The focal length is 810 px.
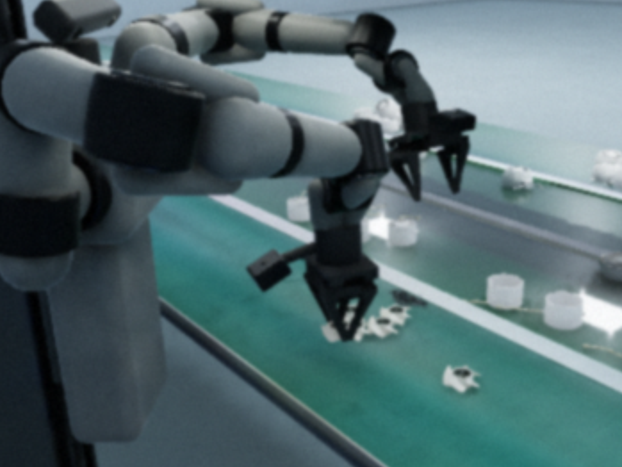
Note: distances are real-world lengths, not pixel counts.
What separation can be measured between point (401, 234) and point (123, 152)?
0.842 meters

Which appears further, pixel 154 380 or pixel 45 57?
pixel 154 380

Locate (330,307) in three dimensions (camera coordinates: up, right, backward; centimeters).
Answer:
(-8.6, 2.3, -94.2)

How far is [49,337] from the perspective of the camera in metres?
1.020

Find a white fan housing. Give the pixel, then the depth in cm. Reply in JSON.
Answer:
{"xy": [564, 316], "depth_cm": 107.5}

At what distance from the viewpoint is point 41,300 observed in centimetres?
100.2

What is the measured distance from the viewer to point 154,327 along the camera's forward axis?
1.106m

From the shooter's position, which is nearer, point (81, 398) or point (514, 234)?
point (81, 398)

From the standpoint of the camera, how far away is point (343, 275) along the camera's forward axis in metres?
0.919

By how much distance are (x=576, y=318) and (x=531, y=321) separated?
0.200 ft

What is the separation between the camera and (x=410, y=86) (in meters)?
1.196

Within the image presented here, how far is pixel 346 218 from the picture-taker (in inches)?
36.75

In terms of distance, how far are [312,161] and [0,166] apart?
1.060ft

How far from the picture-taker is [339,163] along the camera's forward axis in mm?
783

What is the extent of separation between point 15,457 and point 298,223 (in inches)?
25.77

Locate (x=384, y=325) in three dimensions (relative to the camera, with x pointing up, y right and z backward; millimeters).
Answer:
(-122, 97, -1073)

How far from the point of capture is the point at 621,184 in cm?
172.7

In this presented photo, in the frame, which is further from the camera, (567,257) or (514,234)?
(514,234)
